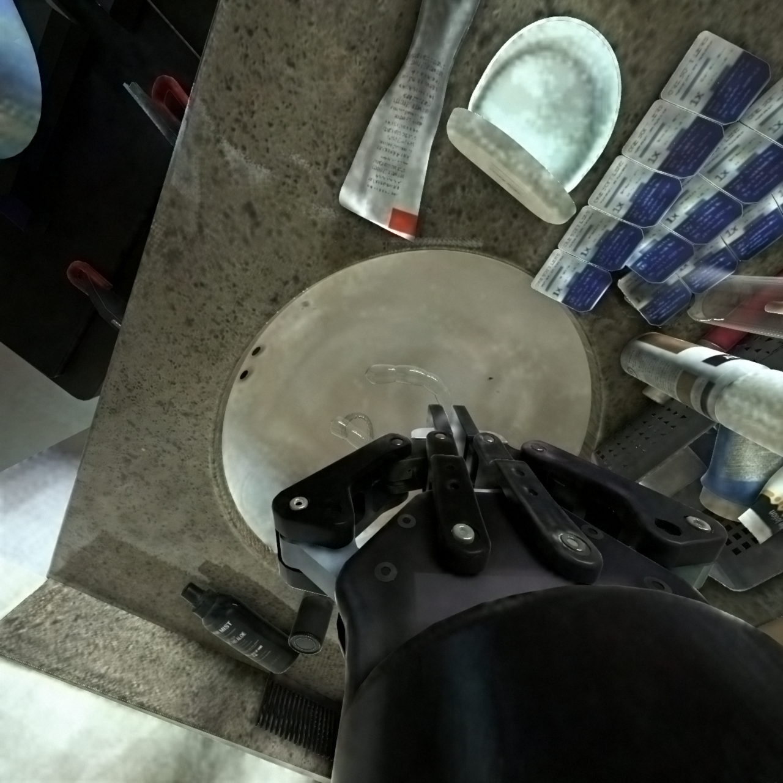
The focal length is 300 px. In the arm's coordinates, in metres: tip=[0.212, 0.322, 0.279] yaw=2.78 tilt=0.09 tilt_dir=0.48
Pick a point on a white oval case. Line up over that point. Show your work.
White oval case: at (522, 143)
Spot straight below the gripper: (431, 336)
Error right in the image ≈ 0.037 m
Error up in the image ≈ 0.153 m
Image right, in the arm's axes = (cos(yaw), sin(yaw)) = (cos(2.78), sin(2.78)) = (-0.935, 0.354)
Image up, in the arm's axes = (-sin(yaw), cos(yaw)) = (-0.354, -0.935)
Move = error right × image right + error up × image up = 0.037 × (-0.935, 0.354) + 0.153 × (-0.354, -0.935) = (-0.089, -0.130) m
New position = tip + move = (0.212, 0.322) + (-0.089, -0.130) = (0.123, 0.192) m
Length of the move = √((-0.089)² + (-0.130)²) = 0.158 m
Lined up already (within 0.02 m)? 0.158 ≥ 0.02, so no
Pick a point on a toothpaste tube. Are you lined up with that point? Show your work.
Toothpaste tube: at (378, 196)
Spot straight below the gripper: (431, 336)
Error right in the image ≈ -0.052 m
Error up in the image ≈ 0.120 m
Image right, in the arm's axes = (cos(yaw), sin(yaw)) = (cos(2.78), sin(2.78)) = (-0.935, 0.354)
Image up, in the arm's axes = (-sin(yaw), cos(yaw)) = (-0.354, -0.935)
Move = error right × image right + error up × image up = -0.052 × (-0.935, 0.354) + 0.120 × (-0.354, -0.935) = (0.006, -0.131) m
New position = tip + move = (0.212, 0.322) + (0.006, -0.131) = (0.218, 0.191) m
Length of the move = √(0.006² + (-0.131)²) = 0.131 m
Lined up (within 0.02 m)? 0.131 ≥ 0.02, so no
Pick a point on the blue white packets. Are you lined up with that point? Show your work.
Blue white packets: at (656, 147)
Spot straight below the gripper: (431, 336)
Error right in the image ≈ 0.114 m
Error up in the image ≈ 0.152 m
Image right, in the arm's axes = (cos(yaw), sin(yaw)) = (cos(2.78), sin(2.78)) = (-0.935, 0.354)
Image up, in the arm's axes = (-sin(yaw), cos(yaw)) = (-0.354, -0.935)
Move = error right × image right + error up × image up = 0.114 × (-0.935, 0.354) + 0.152 × (-0.354, -0.935) = (-0.160, -0.102) m
New position = tip + move = (0.212, 0.322) + (-0.160, -0.102) = (0.052, 0.220) m
Length of the move = √((-0.160)² + (-0.102)²) = 0.190 m
Lined up (within 0.02 m)? 0.190 ≥ 0.02, so no
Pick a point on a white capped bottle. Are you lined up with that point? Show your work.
White capped bottle: at (687, 383)
Spot straight below the gripper: (431, 336)
Error right in the image ≈ 0.142 m
Error up in the image ≈ 0.024 m, ignoring height (the point only appears below the landing spot because of the viewpoint)
Image right, in the arm's axes = (cos(yaw), sin(yaw)) = (cos(2.78), sin(2.78)) = (-0.935, 0.354)
Image up, in the arm's axes = (-sin(yaw), cos(yaw)) = (-0.354, -0.935)
Move = error right × image right + error up × image up = 0.142 × (-0.935, 0.354) + 0.024 × (-0.354, -0.935) = (-0.141, 0.028) m
New position = tip + move = (0.212, 0.322) + (-0.141, 0.028) = (0.071, 0.350) m
Length of the move = √((-0.141)² + 0.028²) = 0.144 m
Lined up (within 0.02 m)? 0.144 ≥ 0.02, so no
